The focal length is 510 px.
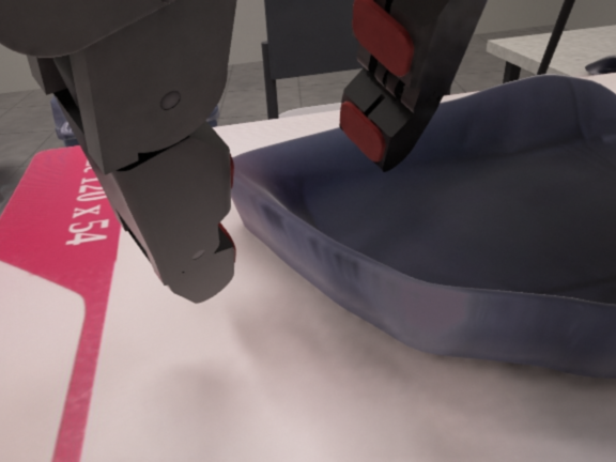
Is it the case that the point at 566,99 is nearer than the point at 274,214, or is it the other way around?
the point at 274,214

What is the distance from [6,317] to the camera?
0.316 meters

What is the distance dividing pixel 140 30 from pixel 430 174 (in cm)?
36.1

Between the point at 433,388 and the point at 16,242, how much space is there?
1.070ft

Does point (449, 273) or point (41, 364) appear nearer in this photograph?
point (41, 364)

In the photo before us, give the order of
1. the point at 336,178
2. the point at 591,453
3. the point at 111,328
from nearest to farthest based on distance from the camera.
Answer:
the point at 591,453 < the point at 111,328 < the point at 336,178

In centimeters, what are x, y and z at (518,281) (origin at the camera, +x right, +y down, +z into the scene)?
(12.6, 3.0, 31.6)

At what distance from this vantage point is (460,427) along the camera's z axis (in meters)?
0.242

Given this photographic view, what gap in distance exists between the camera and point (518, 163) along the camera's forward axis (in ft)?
1.464

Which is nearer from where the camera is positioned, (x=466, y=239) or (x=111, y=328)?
(x=111, y=328)

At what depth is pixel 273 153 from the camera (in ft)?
1.299

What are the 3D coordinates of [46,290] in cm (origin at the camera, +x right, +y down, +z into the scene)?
(-17.7, 4.0, 33.7)

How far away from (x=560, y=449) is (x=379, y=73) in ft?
0.621

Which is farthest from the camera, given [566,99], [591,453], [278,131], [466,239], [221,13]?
[278,131]

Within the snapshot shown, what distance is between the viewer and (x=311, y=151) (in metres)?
0.409

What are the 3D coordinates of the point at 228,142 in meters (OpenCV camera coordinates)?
(-0.084, -0.092, 0.533)

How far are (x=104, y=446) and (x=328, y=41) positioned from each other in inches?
36.82

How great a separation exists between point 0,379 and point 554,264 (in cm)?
33.3

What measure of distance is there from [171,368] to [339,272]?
4.18 inches

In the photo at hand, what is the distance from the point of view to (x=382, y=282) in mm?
261

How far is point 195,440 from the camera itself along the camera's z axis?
0.784 feet

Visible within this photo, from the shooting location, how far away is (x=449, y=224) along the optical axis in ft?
1.222

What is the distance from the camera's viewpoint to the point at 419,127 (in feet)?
0.926
